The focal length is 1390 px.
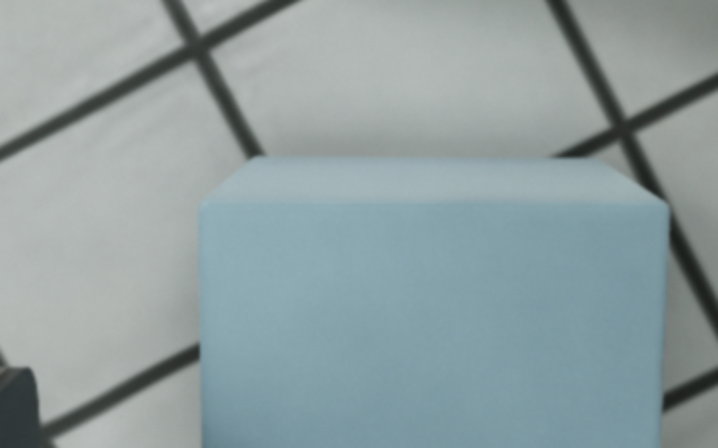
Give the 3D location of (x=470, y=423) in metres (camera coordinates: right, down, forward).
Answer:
(0.012, 0.021, 0.148)

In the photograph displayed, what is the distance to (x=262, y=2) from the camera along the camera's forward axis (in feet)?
0.631

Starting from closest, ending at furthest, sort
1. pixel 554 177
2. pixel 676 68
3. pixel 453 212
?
pixel 453 212
pixel 554 177
pixel 676 68

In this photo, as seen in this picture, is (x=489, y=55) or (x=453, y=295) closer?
(x=453, y=295)

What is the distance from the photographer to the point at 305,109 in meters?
0.194

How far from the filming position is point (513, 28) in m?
0.192

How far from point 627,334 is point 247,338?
40mm

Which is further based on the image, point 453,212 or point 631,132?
point 631,132

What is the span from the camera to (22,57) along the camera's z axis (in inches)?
7.62

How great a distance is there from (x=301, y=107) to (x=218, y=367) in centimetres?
5.7

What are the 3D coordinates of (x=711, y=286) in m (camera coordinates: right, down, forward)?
(0.050, 0.009, 0.197)

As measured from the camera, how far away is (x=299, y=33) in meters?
0.193

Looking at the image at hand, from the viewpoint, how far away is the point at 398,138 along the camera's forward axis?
7.67 inches

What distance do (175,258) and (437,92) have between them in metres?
0.044

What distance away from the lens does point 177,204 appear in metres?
0.197

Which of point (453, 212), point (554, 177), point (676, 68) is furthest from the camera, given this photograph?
point (676, 68)

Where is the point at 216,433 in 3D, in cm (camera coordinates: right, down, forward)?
(-1.5, 2.2, 14.9)

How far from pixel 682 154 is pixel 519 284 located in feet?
0.189

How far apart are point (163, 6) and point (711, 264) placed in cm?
8.5

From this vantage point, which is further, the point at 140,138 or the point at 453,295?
the point at 140,138

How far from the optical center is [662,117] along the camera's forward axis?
0.193m

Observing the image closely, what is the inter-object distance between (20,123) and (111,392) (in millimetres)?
41

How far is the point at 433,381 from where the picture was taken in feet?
0.484
